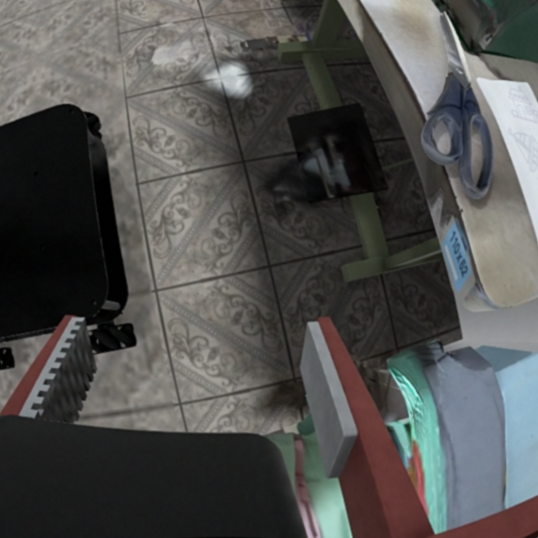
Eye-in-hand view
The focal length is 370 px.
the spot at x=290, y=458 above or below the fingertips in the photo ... Below.
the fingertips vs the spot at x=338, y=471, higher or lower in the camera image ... Higher.
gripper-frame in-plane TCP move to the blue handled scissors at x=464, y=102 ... 23.2 cm right; 8.5 cm up.
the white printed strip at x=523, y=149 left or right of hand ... Right.
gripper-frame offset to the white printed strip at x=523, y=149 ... 30.8 cm right; 5.2 cm up; 20.5 cm forward.
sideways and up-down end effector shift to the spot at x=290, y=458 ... 8.7 cm right; 29.5 cm down.
